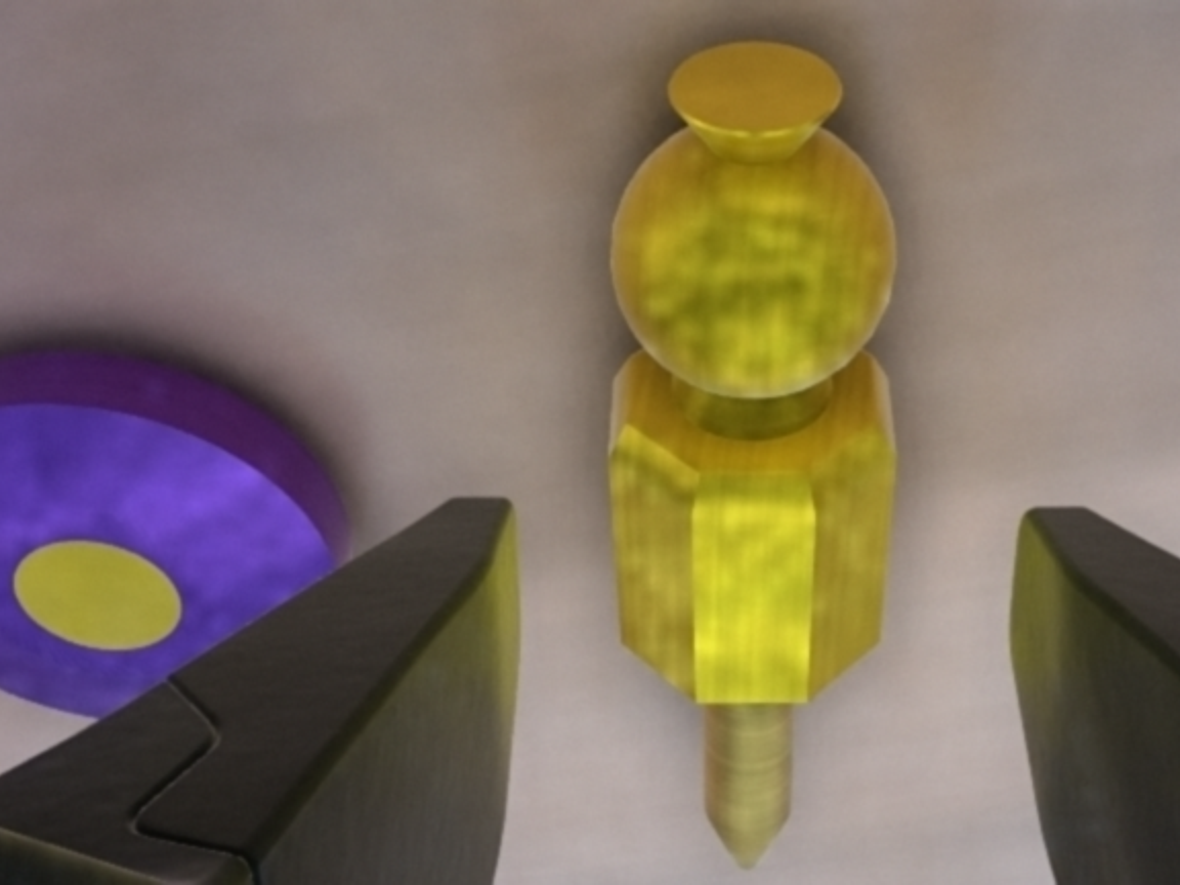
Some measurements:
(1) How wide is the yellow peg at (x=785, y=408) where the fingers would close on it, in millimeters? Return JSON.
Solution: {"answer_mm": 20}
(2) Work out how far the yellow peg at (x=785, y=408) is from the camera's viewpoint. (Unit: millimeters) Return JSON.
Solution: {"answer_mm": 119}
